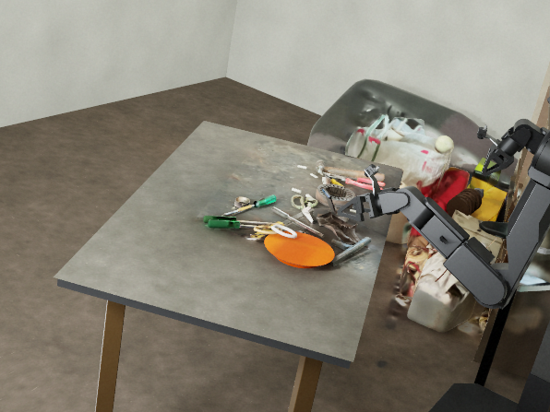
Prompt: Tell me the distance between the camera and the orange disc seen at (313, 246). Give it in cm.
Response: 255

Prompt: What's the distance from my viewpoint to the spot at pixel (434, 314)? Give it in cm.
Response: 370

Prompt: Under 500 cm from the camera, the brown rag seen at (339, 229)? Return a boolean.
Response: True

